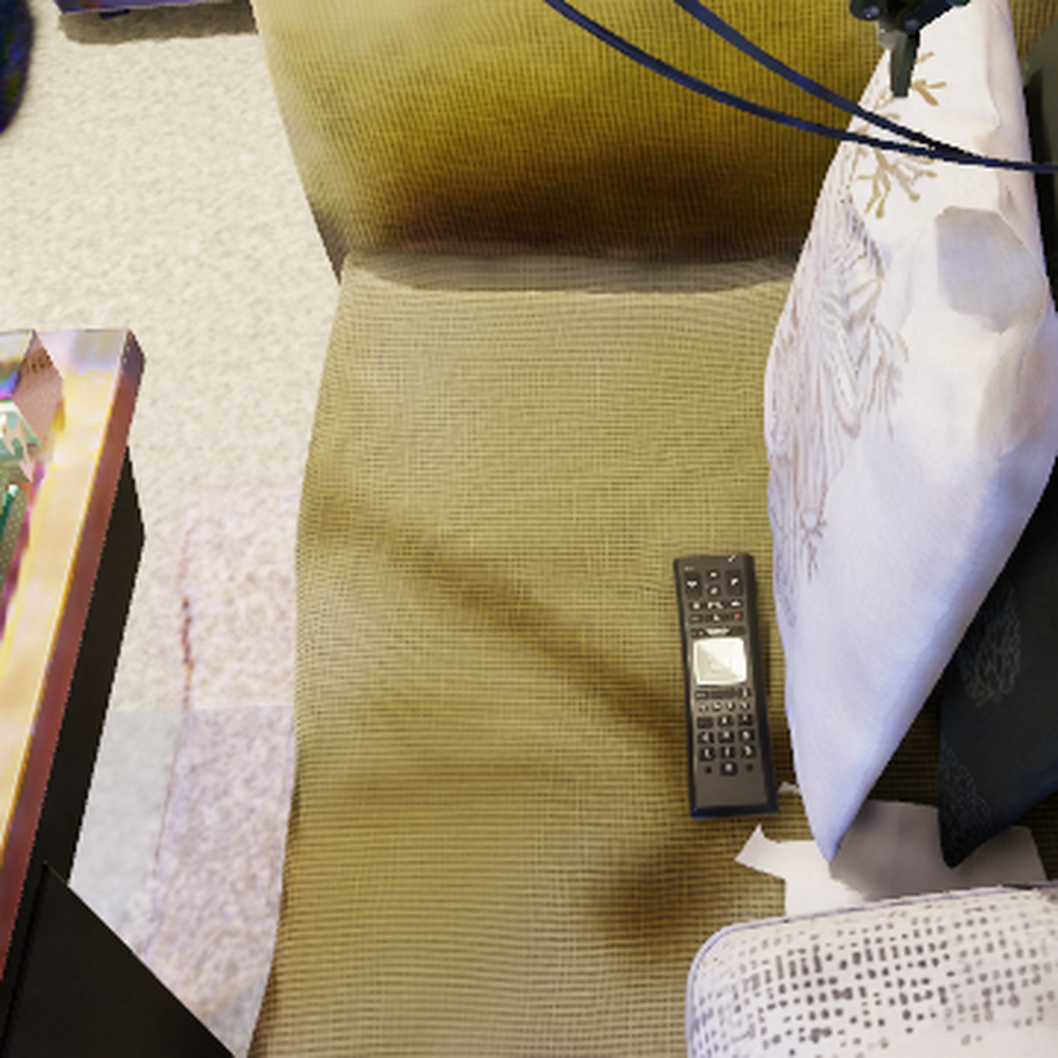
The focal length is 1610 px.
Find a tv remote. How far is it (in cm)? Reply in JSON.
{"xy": [733, 750], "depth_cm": 101.2}
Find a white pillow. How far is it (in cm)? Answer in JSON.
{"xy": [900, 283], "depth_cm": 78.0}
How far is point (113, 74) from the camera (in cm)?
211.7
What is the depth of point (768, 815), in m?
1.01
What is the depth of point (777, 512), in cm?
96.6
